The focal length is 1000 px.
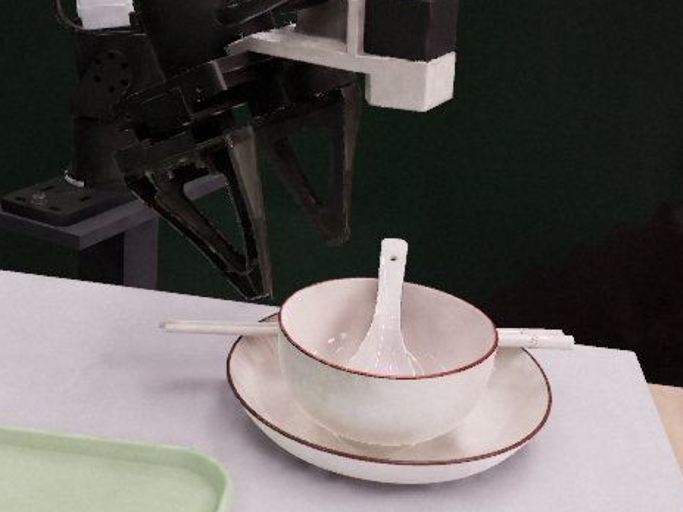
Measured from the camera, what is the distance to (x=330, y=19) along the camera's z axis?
41.9 centimetres

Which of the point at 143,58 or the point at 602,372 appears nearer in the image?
the point at 602,372

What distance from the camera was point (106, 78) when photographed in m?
0.798

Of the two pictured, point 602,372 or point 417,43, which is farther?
point 602,372

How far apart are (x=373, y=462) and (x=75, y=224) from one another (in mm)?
401

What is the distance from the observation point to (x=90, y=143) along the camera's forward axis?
2.729 ft

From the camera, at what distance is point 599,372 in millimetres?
659

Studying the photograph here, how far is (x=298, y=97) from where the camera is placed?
0.443 m

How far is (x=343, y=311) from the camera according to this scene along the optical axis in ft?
1.909

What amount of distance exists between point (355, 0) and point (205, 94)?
0.072 m

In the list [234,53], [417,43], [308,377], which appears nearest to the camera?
[417,43]

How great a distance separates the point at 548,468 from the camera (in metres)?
0.546

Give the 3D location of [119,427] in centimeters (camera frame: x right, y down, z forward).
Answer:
(-12.1, 9.3, 54.3)

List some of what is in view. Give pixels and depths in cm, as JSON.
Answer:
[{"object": "white soup spoon", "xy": [373, 356], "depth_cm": 55.8}, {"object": "cream bowl", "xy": [328, 387], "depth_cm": 48.8}, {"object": "white chopstick", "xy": [211, 328], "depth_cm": 58.3}]

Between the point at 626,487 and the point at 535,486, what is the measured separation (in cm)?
5.1

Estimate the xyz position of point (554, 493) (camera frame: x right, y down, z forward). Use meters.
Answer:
(0.111, 0.124, 0.524)

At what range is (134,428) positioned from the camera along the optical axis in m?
0.543

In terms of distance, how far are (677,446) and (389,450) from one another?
0.204 meters
